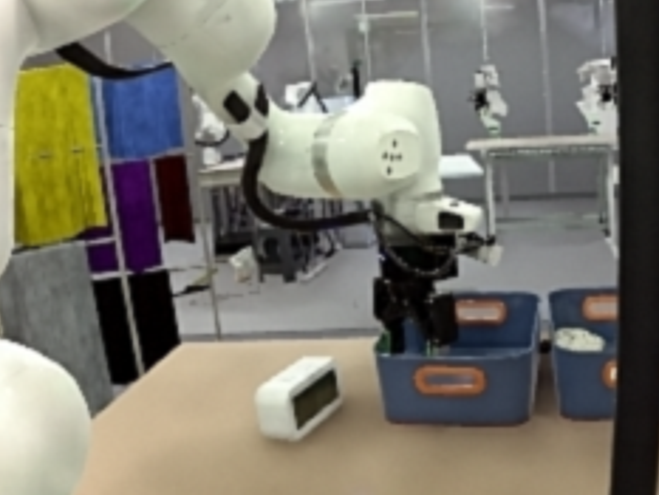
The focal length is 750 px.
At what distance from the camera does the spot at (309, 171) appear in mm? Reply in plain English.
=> Roughly 802 mm.
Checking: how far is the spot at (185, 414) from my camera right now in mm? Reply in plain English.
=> Approximately 1015 mm.
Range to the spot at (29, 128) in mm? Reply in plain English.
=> Around 2217 mm.
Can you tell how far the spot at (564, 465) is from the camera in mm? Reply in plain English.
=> 754 mm, roughly.
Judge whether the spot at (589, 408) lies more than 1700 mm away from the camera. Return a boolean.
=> false
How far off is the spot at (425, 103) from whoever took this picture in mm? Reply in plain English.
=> It's 840 mm away.
